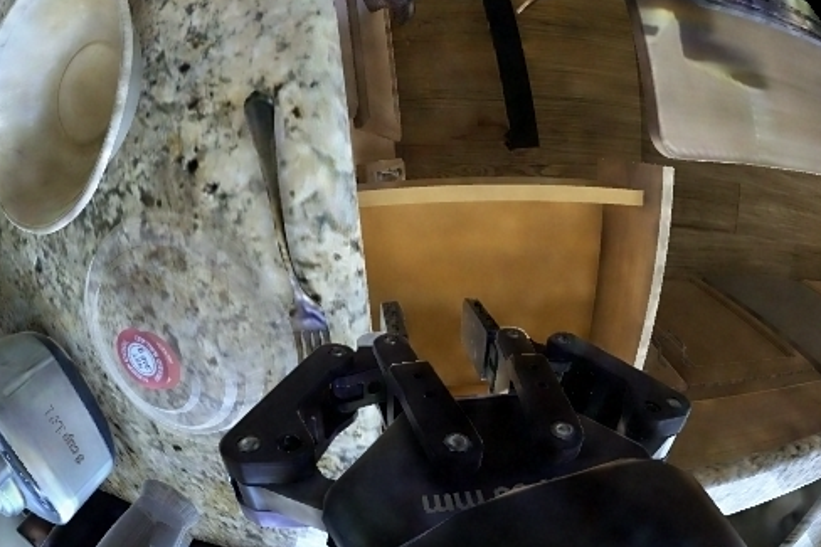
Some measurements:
Camera view: the clear plastic lid at pixel <202, 322> left or right of the gripper?
left
Compute the distance along the gripper's forward axis from the finger tips to the translucent gray container at pixel <162, 524>. Measure in centimetres. Number only.
7.2
With 8.1 centimetres more along my pointing direction, would I still be short of the clear plastic lid at pixel <202, 322>? Yes or no?
no
Where's the white bowl at pixel <41, 122> relative to you, gripper frame, all three ways? Measure in centimetres. Number only. Positive means right and down and forward.
-31.0, -14.6, +11.3
Which is nearer the fingertip pads, point <281, 268> or point <88, 105>?
point <281, 268>
Along the line the hand is pointing, how far ahead of the fingertips does point <524, 307> lie? Measure in centimetres. Number only.
20.4
Quick one: lateral offset from the jaws to the translucent gray container at pixel <162, 524>? Measure in centimetres. Number only. Positive means right.
-26.6
What's the lateral misalignment of point <524, 307> relative to the jaws? Measure in centimetres. Number only. Use signs: + is right.
+15.3
